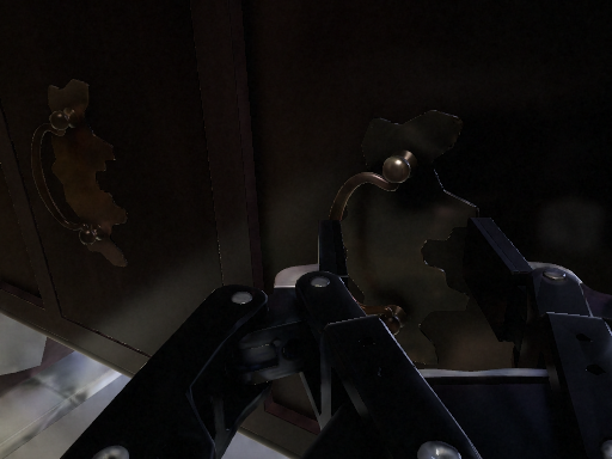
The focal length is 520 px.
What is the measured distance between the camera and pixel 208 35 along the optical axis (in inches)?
7.45

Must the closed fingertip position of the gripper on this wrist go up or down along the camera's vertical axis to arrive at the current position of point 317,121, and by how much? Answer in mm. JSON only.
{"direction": "up", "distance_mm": 44}

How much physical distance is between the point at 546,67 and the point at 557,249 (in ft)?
0.179

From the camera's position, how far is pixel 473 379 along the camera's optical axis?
0.306 feet

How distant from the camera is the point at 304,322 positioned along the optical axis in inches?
4.71

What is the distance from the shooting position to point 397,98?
0.167 m

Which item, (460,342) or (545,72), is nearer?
(545,72)

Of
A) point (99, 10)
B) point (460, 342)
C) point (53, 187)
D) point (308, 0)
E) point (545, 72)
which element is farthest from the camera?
point (53, 187)

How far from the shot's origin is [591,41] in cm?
13.4

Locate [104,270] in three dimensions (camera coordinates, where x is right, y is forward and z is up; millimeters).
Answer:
(-114, 294, -23)

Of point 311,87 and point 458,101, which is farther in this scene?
point 311,87

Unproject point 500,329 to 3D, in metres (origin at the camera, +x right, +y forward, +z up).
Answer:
(0.052, 0.139, -0.027)

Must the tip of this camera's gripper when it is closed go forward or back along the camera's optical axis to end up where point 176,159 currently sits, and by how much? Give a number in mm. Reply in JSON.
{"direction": "forward", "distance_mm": 55}

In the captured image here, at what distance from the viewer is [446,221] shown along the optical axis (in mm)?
174

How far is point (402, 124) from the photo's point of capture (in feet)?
0.554

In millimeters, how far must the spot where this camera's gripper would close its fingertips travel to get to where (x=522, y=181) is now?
42

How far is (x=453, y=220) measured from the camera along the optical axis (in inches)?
6.79

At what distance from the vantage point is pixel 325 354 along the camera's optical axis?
0.103 m

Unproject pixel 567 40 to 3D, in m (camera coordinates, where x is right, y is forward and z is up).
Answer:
(0.069, 0.136, 0.050)

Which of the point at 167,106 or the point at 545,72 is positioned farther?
the point at 167,106

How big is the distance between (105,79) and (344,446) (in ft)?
0.665

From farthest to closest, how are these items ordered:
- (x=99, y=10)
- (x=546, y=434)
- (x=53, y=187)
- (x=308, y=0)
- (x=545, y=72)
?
(x=53, y=187), (x=99, y=10), (x=308, y=0), (x=545, y=72), (x=546, y=434)

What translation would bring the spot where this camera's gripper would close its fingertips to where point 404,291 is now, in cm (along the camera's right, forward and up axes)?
(0.6, 2.4, -1.8)

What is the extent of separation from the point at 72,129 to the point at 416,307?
18.6cm

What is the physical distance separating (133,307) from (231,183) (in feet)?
0.401

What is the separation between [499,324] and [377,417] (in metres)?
0.073

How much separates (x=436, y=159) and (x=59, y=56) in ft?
0.599
